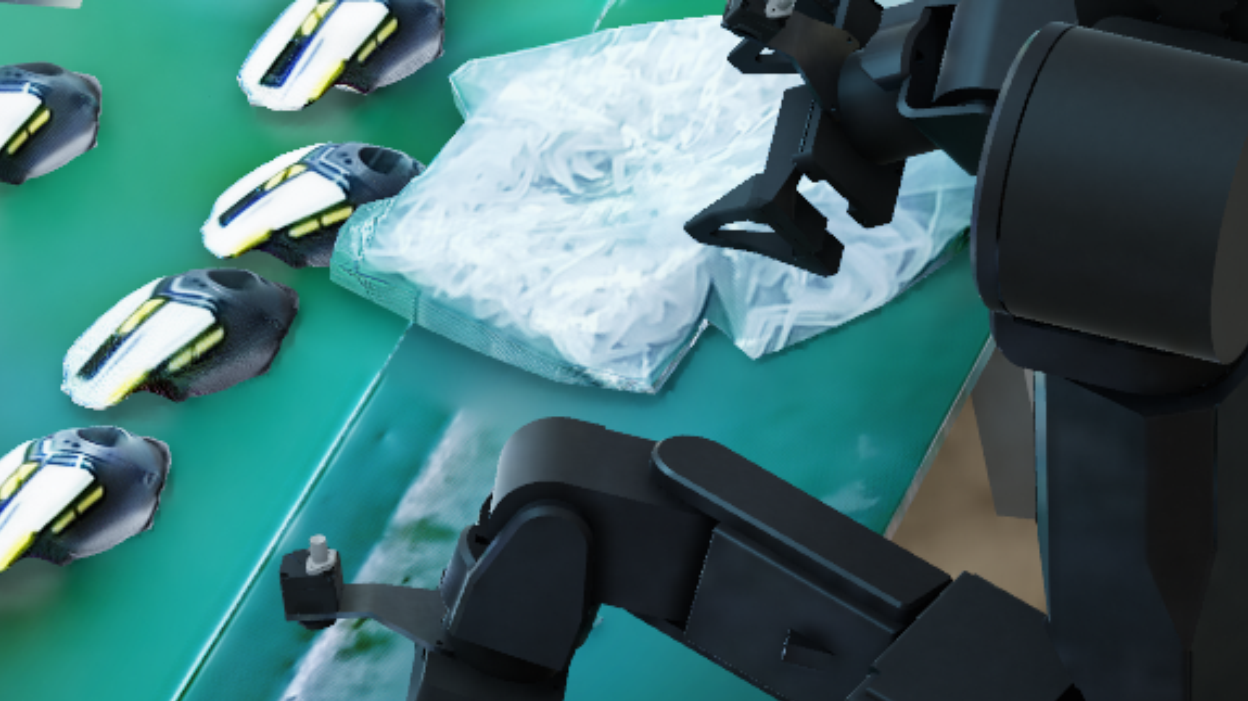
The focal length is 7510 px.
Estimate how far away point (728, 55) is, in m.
3.75
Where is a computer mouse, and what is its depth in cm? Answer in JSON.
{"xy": [250, 315], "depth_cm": 379.7}
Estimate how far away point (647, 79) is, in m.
3.87
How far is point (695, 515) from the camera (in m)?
3.35
